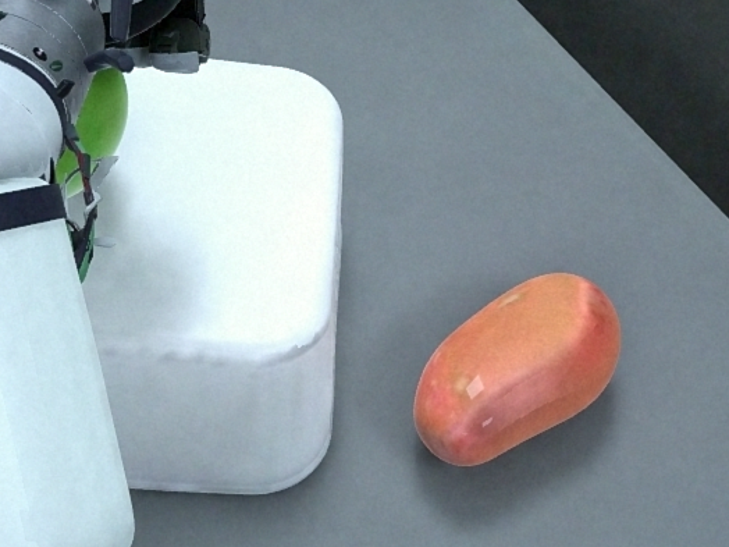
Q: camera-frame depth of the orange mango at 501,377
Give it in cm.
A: 96.2 centimeters.
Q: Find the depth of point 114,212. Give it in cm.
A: 95.1 centimeters.
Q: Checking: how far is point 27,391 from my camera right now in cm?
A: 39.2 centimeters.
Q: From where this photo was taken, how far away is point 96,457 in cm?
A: 40.4 centimeters.
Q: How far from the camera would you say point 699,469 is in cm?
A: 101.1 centimeters.
